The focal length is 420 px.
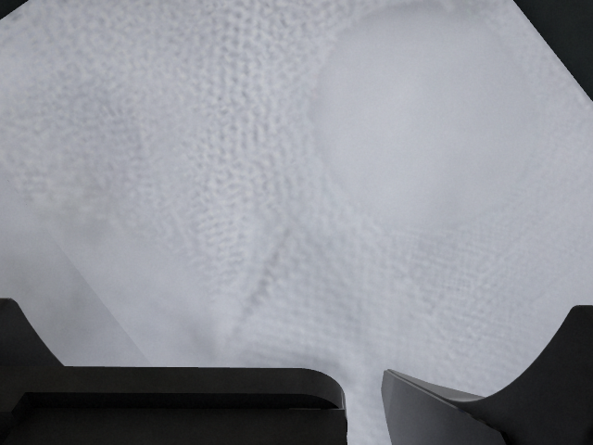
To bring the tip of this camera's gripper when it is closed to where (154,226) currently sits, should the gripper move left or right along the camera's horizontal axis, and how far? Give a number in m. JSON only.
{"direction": "left", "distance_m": 0.060}

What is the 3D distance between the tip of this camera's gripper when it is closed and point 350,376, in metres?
0.023

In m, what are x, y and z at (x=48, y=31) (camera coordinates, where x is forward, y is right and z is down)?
(0.178, -0.102, -0.078)

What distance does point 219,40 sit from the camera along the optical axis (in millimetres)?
175

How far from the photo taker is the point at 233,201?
0.172 metres

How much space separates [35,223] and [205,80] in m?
0.090

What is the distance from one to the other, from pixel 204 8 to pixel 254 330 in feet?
0.441

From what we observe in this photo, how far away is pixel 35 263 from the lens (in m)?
0.174

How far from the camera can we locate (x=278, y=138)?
0.567ft

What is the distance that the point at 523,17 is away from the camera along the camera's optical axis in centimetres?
17.2

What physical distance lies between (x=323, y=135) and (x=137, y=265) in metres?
0.092

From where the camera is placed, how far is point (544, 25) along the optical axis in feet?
0.570

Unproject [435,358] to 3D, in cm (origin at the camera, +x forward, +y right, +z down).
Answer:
(16.6, 5.7, 5.5)

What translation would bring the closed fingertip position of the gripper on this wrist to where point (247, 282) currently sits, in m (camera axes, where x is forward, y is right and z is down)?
(0.014, -0.022, -0.034)

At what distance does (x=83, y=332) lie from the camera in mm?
173

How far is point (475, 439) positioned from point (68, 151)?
175mm

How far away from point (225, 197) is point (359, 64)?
0.078m

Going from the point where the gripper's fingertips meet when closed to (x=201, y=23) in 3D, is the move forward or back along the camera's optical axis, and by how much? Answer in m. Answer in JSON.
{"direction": "forward", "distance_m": 0.019}

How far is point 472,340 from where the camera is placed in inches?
6.55

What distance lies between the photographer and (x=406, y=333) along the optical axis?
16.7cm

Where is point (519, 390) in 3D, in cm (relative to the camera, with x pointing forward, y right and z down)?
(6.4, 3.5, 2.6)

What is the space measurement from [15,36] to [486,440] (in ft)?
0.708
